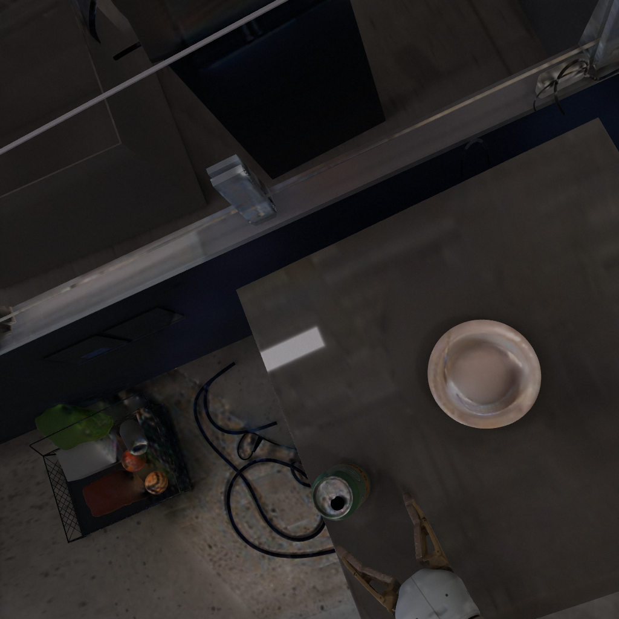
viewer distance to the striped ball seen at (153, 484) (m) ... 1.83
the bowl seen at (474, 378) camera range (m) ... 0.86
Distance (the grey can seen at (133, 440), the bowl seen at (474, 378)) (m) ... 1.29
Distance (the black wire basket seen at (79, 502), the reddish-brown slab seen at (118, 484)) (m) ... 0.20
the grey can seen at (133, 440) depth (m) ... 1.83
the green soda can seen at (349, 492) or the black wire basket seen at (79, 502) nearer camera ... green soda can
the reddish-brown slab seen at (118, 484) observed depth (m) ... 1.88
range to the spot at (511, 352) (m) ... 0.83
